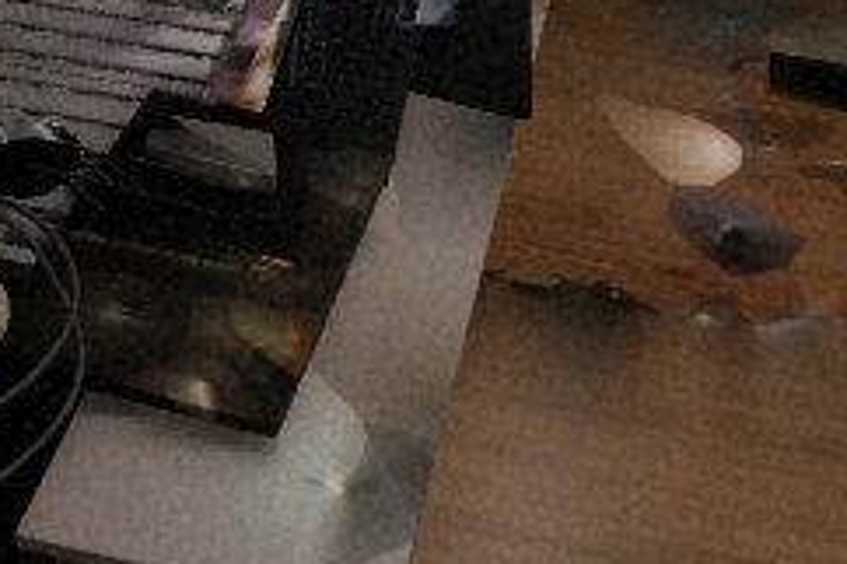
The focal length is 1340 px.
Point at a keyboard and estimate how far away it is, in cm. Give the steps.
Location: (330, 54)
Opposite edges: (290, 24), (416, 52)
Size in the image = √((416 − 290)² + (52 − 24)²) = 129 px
Actual size ≈ 12.9 cm
Distance from the camera = focal length × actual size ÷ size in the image = 1340 × 12.9 ÷ 129 = 134.0 cm
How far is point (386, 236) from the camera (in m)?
1.119
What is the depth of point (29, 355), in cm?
96.8
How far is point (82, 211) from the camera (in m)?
1.080
